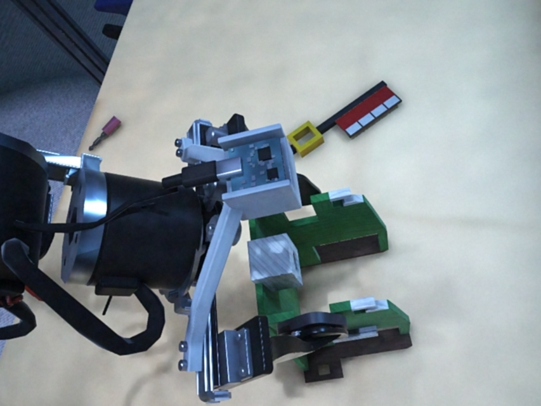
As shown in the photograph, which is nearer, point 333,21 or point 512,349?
point 512,349

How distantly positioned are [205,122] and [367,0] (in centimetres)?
37.9

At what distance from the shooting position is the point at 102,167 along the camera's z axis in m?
0.569

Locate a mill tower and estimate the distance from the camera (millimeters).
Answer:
[338, 213], 338 millimeters

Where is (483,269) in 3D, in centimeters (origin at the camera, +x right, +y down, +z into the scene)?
(19.1, 5.9, 40.2)

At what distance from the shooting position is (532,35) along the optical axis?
19.16 inches

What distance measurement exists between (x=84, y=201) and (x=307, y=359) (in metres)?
0.274

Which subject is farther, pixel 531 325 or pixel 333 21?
pixel 333 21

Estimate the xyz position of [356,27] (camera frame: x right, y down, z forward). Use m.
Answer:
(0.106, -0.217, 0.555)

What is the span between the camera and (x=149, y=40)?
64.5 centimetres

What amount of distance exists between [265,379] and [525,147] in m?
0.335

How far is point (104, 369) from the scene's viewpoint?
457 mm

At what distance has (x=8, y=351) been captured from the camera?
495mm

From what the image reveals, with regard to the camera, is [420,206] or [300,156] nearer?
[420,206]

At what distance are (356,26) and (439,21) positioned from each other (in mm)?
96

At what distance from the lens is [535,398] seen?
353mm

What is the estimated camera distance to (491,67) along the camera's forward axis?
19.04 inches

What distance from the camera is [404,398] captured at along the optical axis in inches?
14.83
